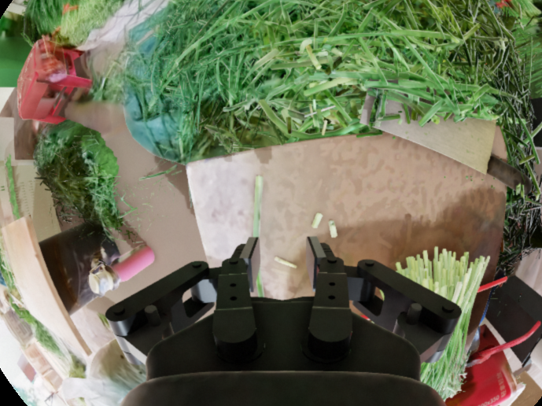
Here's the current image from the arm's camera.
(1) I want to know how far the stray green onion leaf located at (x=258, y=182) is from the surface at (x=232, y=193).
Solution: 3.5 centimeters.
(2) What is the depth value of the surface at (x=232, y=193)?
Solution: 26.4 centimeters.
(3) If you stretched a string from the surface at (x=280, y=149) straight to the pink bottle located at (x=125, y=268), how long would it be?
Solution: 59.2 centimeters.
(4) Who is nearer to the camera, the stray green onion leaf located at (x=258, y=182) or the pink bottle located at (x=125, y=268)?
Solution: The stray green onion leaf.
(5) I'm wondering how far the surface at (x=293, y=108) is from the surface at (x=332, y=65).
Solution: 7.1 centimeters.
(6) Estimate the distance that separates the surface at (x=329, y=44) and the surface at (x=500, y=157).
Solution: 26.9 centimeters.
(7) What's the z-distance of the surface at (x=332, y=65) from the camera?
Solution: 21.2 centimeters.
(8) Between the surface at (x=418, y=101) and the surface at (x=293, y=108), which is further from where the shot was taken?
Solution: The surface at (x=293, y=108).
